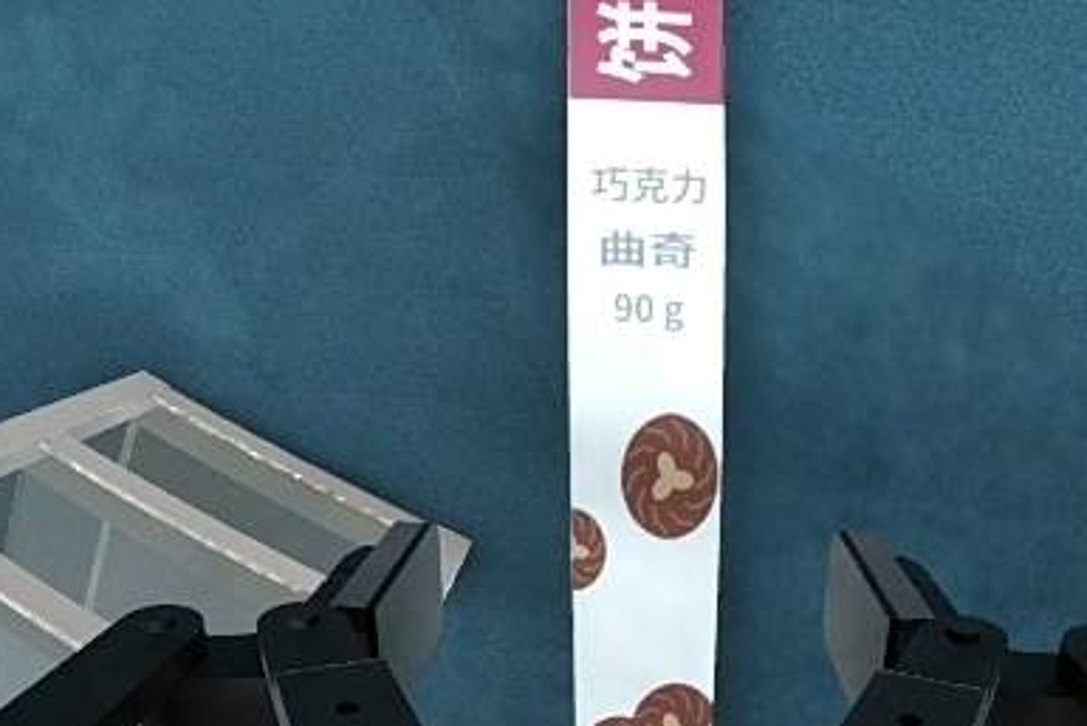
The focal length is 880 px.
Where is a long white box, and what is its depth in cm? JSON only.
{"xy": [628, 103], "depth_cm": 22.4}
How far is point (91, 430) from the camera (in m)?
0.235
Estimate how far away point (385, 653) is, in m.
0.112
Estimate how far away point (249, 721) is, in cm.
9.5
